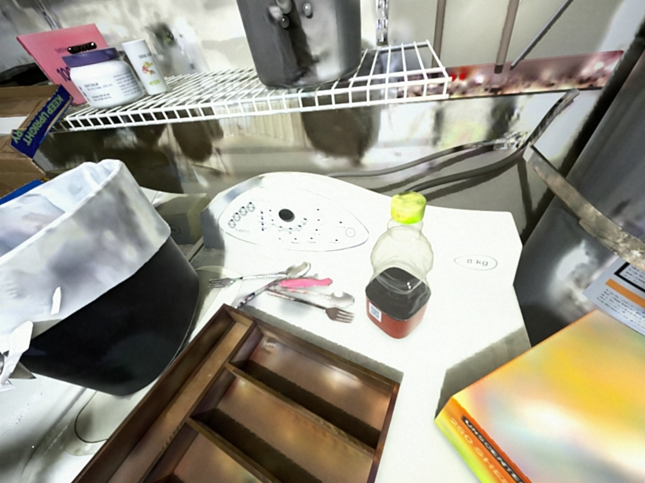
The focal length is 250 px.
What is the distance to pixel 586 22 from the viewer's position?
47.4 cm

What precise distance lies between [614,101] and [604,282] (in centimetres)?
30.5

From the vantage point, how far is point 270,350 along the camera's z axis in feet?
1.343

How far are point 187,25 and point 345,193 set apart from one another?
58.8 centimetres

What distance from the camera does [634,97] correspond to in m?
0.360

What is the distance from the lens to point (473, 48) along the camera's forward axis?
21.00 inches

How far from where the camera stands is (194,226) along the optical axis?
64.1cm

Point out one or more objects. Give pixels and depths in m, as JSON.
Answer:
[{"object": "trash bin", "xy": [68, 269], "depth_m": 0.266}, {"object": "white jar", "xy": [106, 76], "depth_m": 0.457}, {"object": "small white bottle", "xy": [147, 68], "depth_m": 0.490}]

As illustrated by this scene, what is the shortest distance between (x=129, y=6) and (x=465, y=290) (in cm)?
99.6

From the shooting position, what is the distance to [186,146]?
0.861 metres

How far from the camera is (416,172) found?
0.757 metres

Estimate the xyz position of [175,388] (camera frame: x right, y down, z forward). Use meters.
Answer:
(-0.221, 0.222, 0.377)

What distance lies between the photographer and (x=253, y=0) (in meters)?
0.321

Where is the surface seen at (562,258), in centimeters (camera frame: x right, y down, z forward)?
(46.6, 3.2, 48.0)

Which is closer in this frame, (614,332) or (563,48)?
(614,332)

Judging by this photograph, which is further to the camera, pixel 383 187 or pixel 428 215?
pixel 383 187

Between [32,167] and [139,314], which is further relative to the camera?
[32,167]

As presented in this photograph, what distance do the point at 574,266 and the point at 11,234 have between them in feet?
3.005
